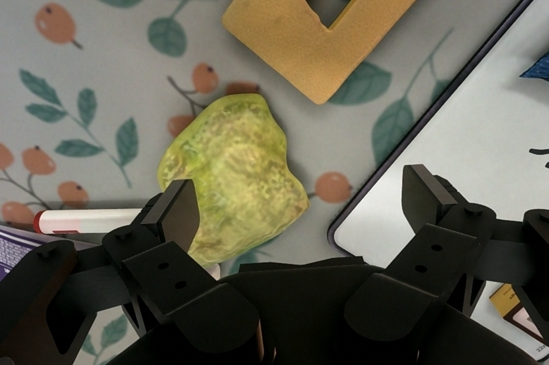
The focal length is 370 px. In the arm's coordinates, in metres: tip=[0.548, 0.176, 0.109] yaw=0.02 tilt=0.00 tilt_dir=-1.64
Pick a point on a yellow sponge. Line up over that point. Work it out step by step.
Yellow sponge: at (313, 57)
Going straight down, the gripper lands at: (297, 131)
Offset right in the image ≈ 0.011 m
Offset up in the image ≈ 0.049 m
Image right, in the arm's axes = (cos(yaw), sin(yaw)) = (cos(0.02), sin(0.02)) = (1.000, 0.020)
Image up, in the arm's axes = (-sin(yaw), cos(yaw)) = (-0.020, 1.000)
Move = offset right * image right + offset up * image up = 0.011 * (1.000, 0.020) + 0.049 * (-0.020, 1.000) = (0.010, 0.049) m
Target = tip + move = (0.548, 0.176) + (0.010, 0.049) = (0.558, 0.225) m
Distance to move = sqrt(0.010^2 + 0.049^2) = 0.050 m
Already lined up (within 0.02 m)? 0.050 >= 0.02, so no
